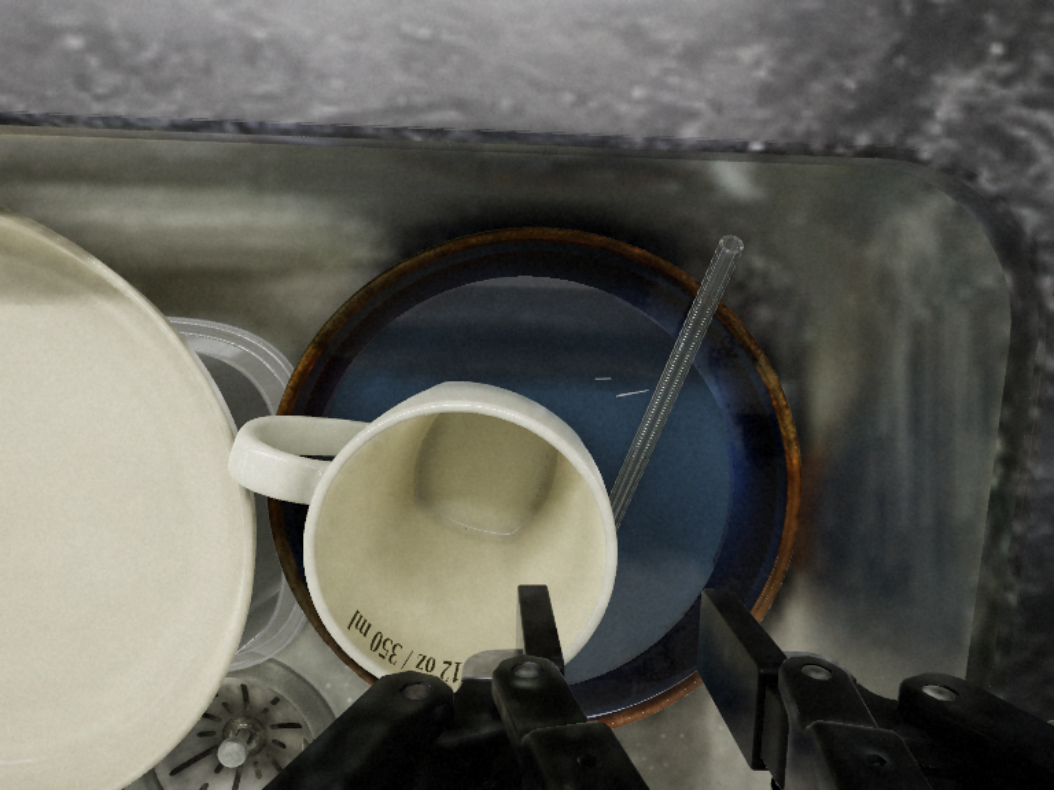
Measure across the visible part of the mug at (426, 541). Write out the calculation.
True size ~ 9.2 cm
Edges: (303, 565), (610, 506)
Apparent size = sqrt((610 - 303)**2 + (565 - 506)**2) = 313 px
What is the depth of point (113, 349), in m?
0.243
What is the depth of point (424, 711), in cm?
10.4
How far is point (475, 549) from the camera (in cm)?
29.4
